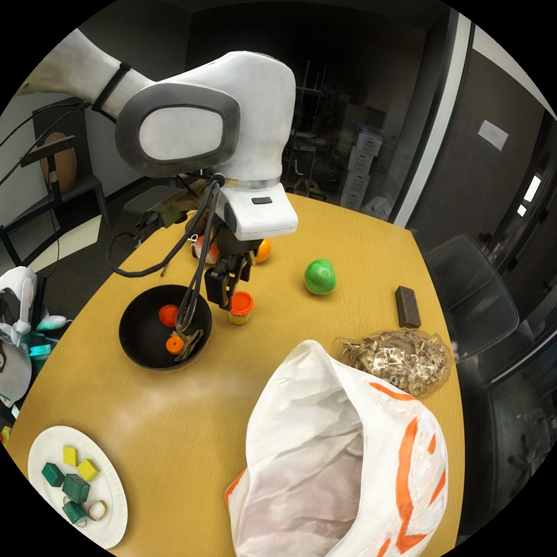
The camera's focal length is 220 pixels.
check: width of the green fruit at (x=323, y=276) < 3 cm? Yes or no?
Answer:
No.
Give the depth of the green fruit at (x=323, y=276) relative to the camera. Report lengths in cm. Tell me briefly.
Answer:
46.9 cm, roughly.
